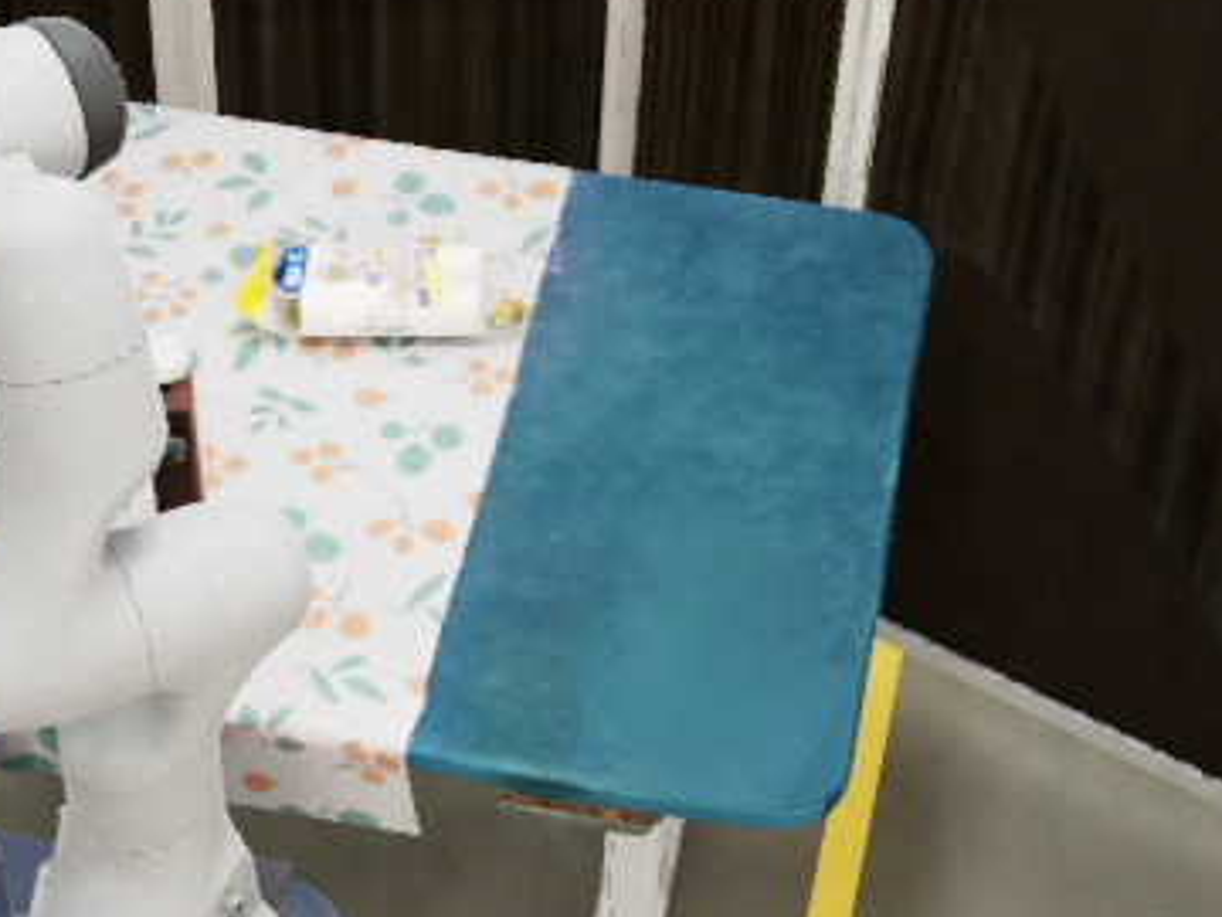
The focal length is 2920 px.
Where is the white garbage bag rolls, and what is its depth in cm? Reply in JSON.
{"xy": [426, 303], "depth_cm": 254.3}
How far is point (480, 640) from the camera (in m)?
2.36
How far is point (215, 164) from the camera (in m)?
2.72
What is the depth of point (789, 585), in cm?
240.2
